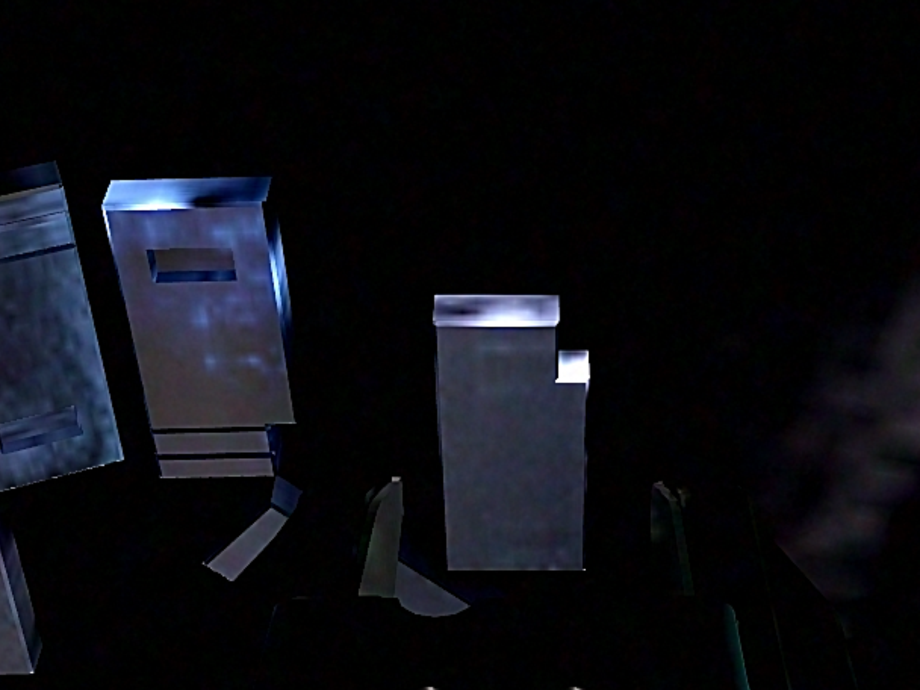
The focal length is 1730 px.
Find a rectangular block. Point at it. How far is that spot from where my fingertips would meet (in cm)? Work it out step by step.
Where the fingertips would meet: pixel (517, 484), depth ≈ 21.5 cm
Rectangular block: pixel (486, 407), depth ≈ 21.3 cm
Ahead = object depth - fingertip depth = 21.3 - 21.5 = -0.2 cm
Right of the fingertips ≈ -0.4 cm
Down from the fingertips ≈ -1.0 cm
Distance = √(ahead² + right² + down²) = √((-0.2)² + (-0.4)² + (-1.0)²) = 1.1 cm
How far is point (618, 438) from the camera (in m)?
0.224
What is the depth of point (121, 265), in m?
0.201
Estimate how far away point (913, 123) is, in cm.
19.7
